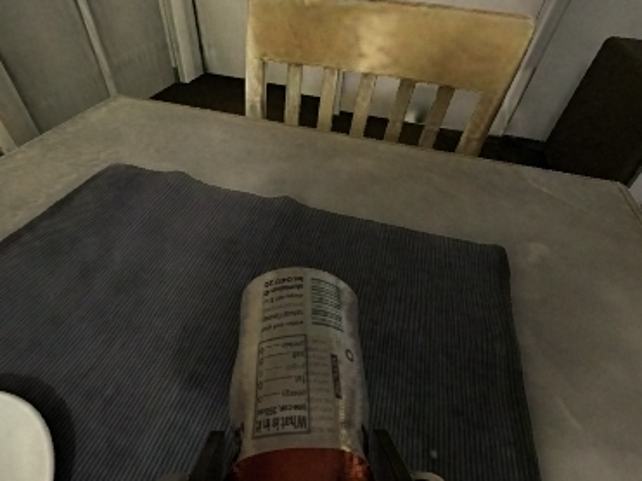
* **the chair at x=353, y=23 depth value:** 51.8 cm.
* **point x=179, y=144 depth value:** 43.7 cm.
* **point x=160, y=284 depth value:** 27.2 cm.
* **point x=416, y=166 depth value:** 44.0 cm.
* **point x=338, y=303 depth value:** 17.2 cm.
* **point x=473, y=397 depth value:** 23.3 cm.
